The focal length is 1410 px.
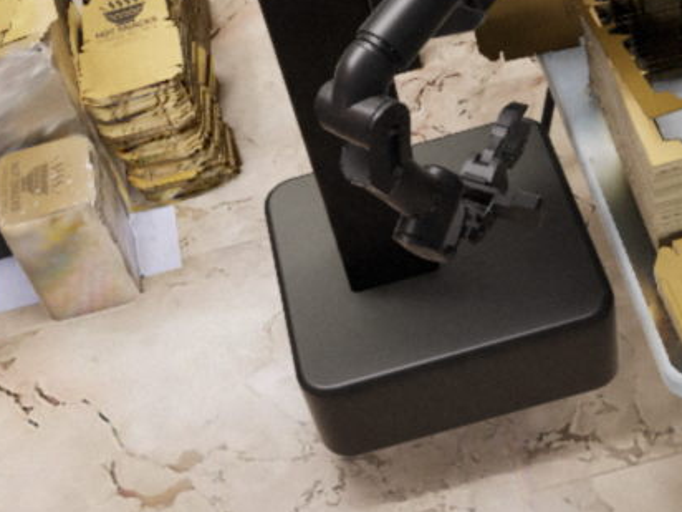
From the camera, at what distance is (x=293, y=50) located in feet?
7.47

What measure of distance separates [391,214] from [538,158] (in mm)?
434

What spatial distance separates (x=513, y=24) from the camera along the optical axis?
252.3cm

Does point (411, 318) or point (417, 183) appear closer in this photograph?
point (417, 183)

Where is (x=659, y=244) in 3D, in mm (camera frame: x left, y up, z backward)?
(-478, 17, -2101)

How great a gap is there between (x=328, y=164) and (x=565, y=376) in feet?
2.10

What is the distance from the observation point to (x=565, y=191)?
2807 mm

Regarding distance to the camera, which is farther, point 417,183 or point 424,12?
point 417,183

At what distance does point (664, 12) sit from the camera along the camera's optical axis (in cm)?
229.5

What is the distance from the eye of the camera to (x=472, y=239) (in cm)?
218.6

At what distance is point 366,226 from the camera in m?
2.62

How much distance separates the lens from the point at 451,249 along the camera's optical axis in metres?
2.16

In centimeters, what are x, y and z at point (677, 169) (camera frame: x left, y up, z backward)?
(-48.0, 12.2, -199.1)

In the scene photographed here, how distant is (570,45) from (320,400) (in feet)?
2.61

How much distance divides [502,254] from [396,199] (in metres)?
0.74

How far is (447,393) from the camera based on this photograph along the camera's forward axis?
2.68 m

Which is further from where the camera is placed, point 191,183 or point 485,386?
point 191,183
